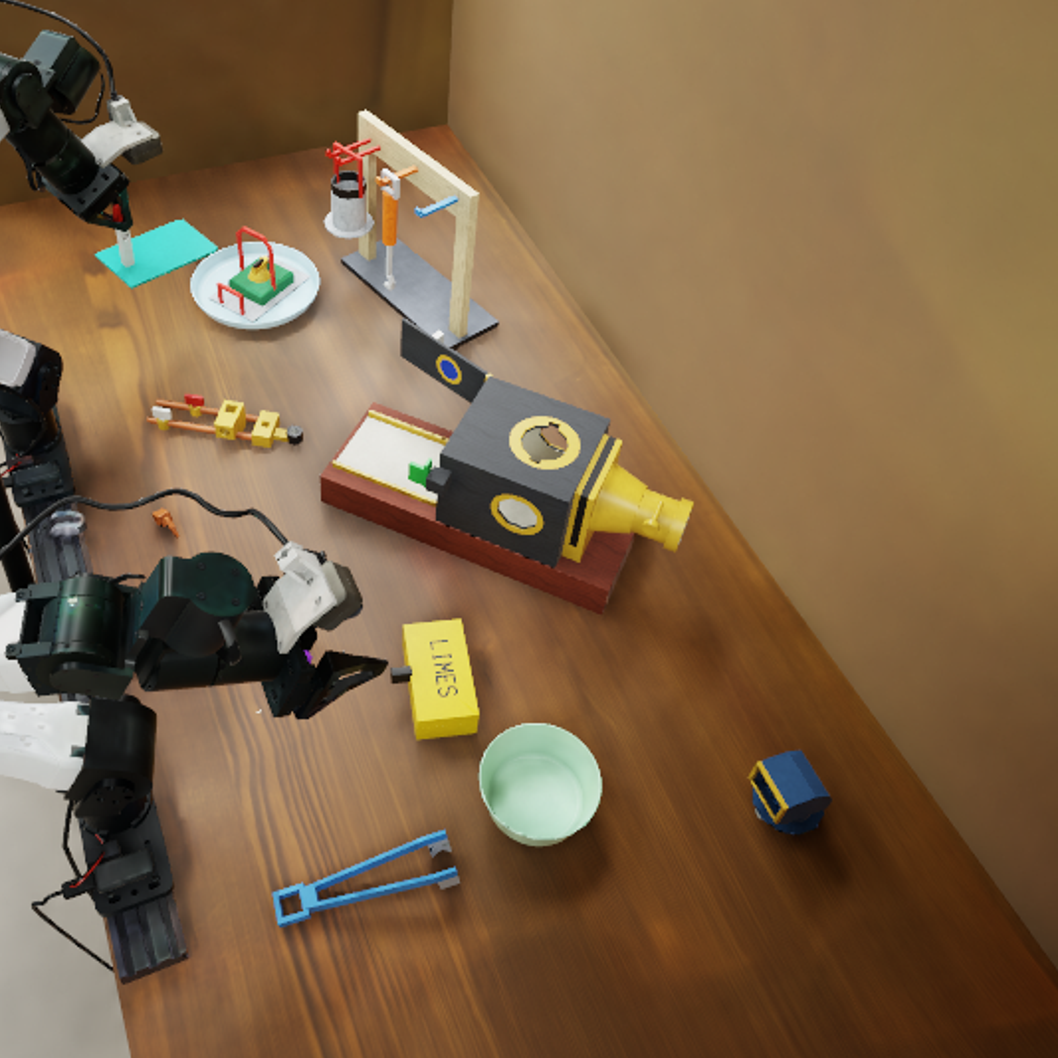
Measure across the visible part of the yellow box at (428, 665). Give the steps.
Physical span: about 12.4 cm
Edge pixels: (420, 622), (442, 736)
Apparent span = sqrt((442 - 420)^2 + (736 - 622)^2) = 116 px
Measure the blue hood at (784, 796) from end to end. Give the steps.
Physical span: about 7.5 cm
Edge pixels: (755, 811), (819, 778)
Apparent span = sqrt((819 - 755)^2 + (811 - 778)^2) = 72 px
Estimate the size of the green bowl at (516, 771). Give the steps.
Physical span: about 12.1 cm
Edge pixels: (512, 727), (568, 838)
Apparent span = sqrt((568 - 512)^2 + (838 - 727)^2) = 124 px
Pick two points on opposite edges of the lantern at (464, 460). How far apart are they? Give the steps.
Physical span: about 36.7 cm
Edge pixels: (368, 410), (631, 546)
Apparent span = sqrt((631 - 368)^2 + (546 - 410)^2) = 296 px
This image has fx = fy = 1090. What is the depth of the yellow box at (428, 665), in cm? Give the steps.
Distance = focal length * physical span / apparent span = 1090 * 12.4 / 116 = 116.5 cm
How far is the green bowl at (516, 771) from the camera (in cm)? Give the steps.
Distance = focal length * physical span / apparent span = 1090 * 12.1 / 124 = 106.4 cm
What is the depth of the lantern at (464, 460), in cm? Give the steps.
Distance = focal length * physical span / apparent span = 1090 * 36.7 / 296 = 135.1 cm
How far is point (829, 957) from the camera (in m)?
1.01
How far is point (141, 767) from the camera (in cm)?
93.1
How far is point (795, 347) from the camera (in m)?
1.15
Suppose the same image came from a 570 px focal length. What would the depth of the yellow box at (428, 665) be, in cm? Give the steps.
Distance = focal length * physical span / apparent span = 570 * 12.4 / 116 = 60.9 cm
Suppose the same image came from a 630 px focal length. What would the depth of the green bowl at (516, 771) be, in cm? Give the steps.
Distance = focal length * physical span / apparent span = 630 * 12.1 / 124 = 61.5 cm
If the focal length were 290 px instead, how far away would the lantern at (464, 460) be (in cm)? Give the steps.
Distance = focal length * physical span / apparent span = 290 * 36.7 / 296 = 36.0 cm
